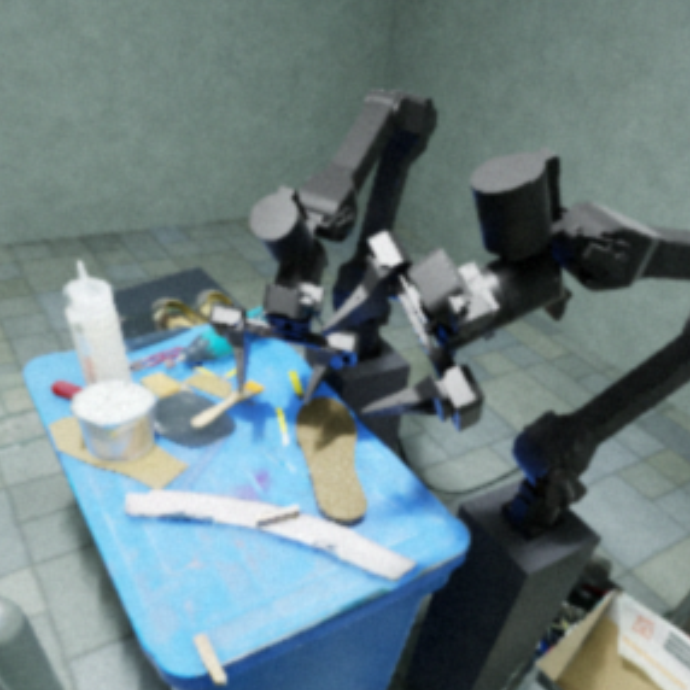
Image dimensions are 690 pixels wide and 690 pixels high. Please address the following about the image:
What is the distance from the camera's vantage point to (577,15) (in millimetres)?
2182

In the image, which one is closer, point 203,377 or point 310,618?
point 310,618

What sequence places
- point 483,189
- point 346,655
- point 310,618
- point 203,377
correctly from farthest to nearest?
point 203,377 → point 346,655 → point 310,618 → point 483,189

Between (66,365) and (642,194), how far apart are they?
1.811 metres

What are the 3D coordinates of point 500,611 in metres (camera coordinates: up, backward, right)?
(-0.368, -0.742, 0.213)

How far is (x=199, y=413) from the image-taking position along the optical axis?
0.898m

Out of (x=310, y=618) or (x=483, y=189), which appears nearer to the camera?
(x=483, y=189)

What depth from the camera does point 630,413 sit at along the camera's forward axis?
676 millimetres

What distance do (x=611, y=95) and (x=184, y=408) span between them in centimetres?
182.2

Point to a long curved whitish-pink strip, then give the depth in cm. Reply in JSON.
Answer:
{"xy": [179, 503], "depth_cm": 72.8}

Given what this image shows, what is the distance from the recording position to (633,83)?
2.034 metres

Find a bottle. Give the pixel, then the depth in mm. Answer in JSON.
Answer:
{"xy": [6, 630], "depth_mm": 812}

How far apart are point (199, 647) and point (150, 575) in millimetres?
122

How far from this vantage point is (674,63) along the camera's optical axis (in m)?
1.920

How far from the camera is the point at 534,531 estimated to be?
728 millimetres

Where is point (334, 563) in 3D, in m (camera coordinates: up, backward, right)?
(-0.267, -0.675, -0.015)

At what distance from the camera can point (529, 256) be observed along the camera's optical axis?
540mm

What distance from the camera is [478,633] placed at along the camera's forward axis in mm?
793

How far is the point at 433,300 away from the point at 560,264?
0.531ft
